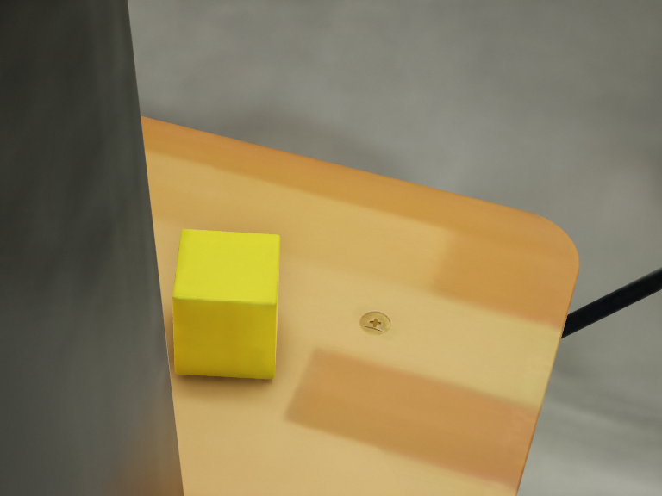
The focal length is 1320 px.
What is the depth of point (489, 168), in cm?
130.8
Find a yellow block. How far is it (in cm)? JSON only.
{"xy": [224, 276], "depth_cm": 36.0}
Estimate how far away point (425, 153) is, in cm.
132.0
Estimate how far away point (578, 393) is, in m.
1.11
